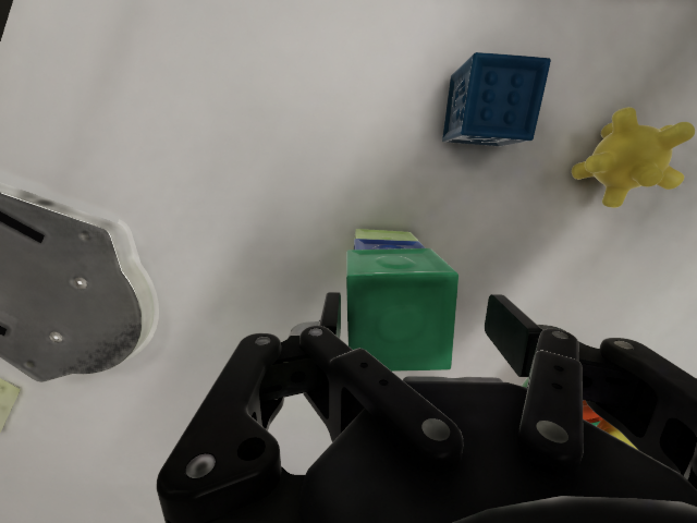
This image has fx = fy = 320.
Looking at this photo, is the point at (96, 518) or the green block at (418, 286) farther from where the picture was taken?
The point at (96, 518)
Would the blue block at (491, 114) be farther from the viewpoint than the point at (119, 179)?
No
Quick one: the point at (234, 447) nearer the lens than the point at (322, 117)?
Yes
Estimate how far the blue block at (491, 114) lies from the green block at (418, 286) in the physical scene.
158 mm
